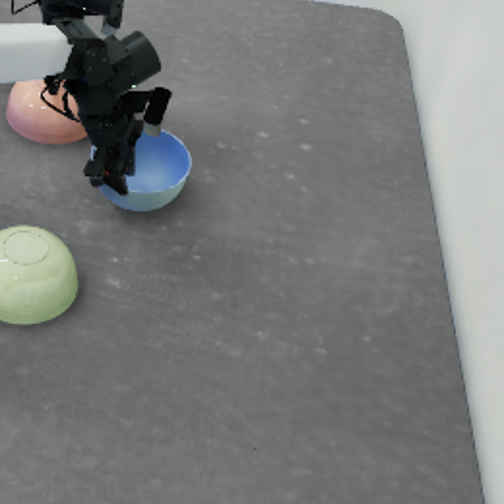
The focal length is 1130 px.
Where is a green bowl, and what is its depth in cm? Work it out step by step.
Location: (8, 287)
Opposite edges: (23, 227), (23, 323)
Size in the image = 323 - 227 = 96 px
Physical size ≈ 12.9 cm
Depth = focal length * physical size / size in the image = 1130 * 12.9 / 96 = 151.8 cm
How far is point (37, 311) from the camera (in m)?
1.476
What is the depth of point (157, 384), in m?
1.439
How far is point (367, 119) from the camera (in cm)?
187.8
